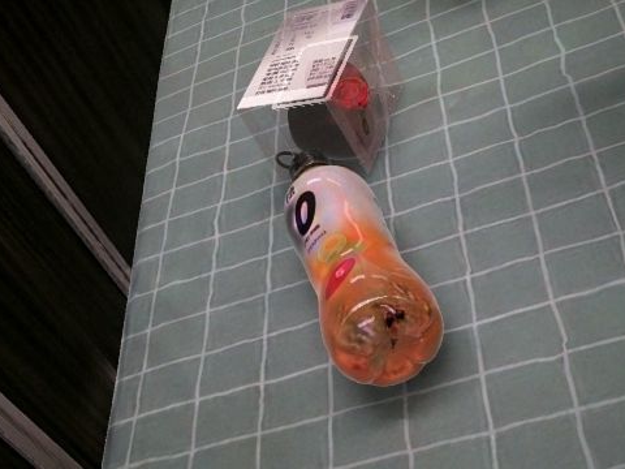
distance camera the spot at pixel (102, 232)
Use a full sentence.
From where the picture was taken, the spot at pixel (102, 232) is about 1512 millimetres away.
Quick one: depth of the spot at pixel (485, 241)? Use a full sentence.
The camera's distance to the spot at pixel (485, 241) comes out to 626 millimetres.
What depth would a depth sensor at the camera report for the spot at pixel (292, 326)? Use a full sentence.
The distance between the lens and the spot at pixel (292, 326) is 649 millimetres.
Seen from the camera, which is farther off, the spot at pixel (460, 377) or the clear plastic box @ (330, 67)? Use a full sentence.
Comparing how far the spot at pixel (460, 377) and the clear plastic box @ (330, 67) are from the camera, the farther is the clear plastic box @ (330, 67).
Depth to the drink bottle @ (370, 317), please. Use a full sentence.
In camera coordinates, the drink bottle @ (370, 317) has a depth of 537 millimetres.
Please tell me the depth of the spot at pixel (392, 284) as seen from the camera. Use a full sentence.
From the lens, the spot at pixel (392, 284) is about 547 millimetres away.
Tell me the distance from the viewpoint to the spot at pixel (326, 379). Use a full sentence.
The spot at pixel (326, 379) lies at roughly 605 millimetres from the camera.
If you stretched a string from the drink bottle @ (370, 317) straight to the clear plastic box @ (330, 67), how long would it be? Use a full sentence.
A string stretched from the drink bottle @ (370, 317) to the clear plastic box @ (330, 67) would measure 229 millimetres.
